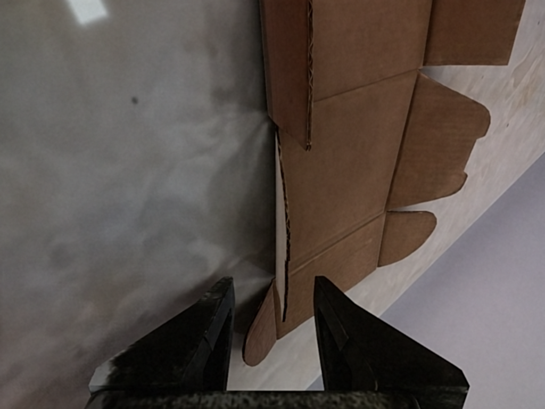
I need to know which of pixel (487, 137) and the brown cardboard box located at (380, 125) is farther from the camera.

Pixel (487, 137)

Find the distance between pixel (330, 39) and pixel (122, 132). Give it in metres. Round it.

Approximately 0.09 m

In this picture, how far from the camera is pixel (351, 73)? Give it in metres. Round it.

Approximately 0.16 m

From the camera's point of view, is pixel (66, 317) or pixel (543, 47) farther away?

Pixel (543, 47)

